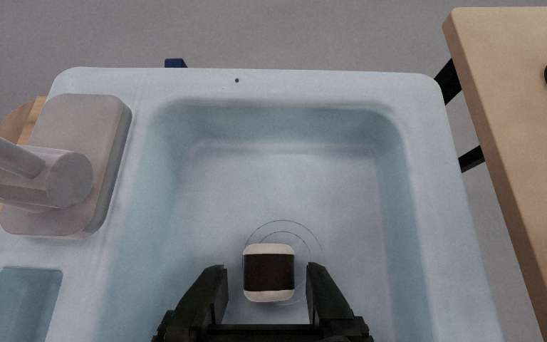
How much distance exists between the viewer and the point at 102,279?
134 mm

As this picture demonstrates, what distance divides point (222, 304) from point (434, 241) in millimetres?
123

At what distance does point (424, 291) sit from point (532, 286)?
0.205 metres

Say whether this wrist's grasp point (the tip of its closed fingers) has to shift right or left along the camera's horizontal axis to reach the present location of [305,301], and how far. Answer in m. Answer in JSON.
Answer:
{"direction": "right", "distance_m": 0.026}

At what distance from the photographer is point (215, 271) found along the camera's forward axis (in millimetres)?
155

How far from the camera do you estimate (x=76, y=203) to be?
0.115 m

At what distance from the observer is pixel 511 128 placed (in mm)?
292

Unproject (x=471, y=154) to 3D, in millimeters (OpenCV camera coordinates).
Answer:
(574, -47, 747)

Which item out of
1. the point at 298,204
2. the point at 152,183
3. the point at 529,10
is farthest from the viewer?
the point at 529,10

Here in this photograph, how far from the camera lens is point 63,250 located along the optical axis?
138 millimetres

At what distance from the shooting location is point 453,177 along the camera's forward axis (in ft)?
0.499

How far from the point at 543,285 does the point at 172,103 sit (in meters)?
0.356

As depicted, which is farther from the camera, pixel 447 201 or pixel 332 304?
pixel 447 201

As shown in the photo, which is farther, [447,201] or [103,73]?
[103,73]

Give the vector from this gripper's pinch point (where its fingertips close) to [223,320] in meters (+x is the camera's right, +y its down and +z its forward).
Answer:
(-0.030, 0.032, 0.011)

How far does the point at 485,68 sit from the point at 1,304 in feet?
1.611

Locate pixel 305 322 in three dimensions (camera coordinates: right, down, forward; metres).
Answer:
(0.021, 0.102, 0.173)

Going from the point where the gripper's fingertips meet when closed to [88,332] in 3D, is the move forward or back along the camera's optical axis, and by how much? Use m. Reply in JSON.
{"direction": "back", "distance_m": 0.038}

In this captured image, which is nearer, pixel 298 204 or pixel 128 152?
pixel 128 152

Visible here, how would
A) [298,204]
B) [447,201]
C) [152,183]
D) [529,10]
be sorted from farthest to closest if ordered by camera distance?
1. [529,10]
2. [298,204]
3. [152,183]
4. [447,201]

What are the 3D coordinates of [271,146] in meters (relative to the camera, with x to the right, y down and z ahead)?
(-0.002, -0.021, 0.220)

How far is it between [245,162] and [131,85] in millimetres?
98

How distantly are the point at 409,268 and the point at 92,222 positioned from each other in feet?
0.591

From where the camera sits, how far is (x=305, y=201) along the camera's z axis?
0.203 meters

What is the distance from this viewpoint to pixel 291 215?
19.9 centimetres

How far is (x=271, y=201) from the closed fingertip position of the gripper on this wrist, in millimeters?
61

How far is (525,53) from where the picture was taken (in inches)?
13.02
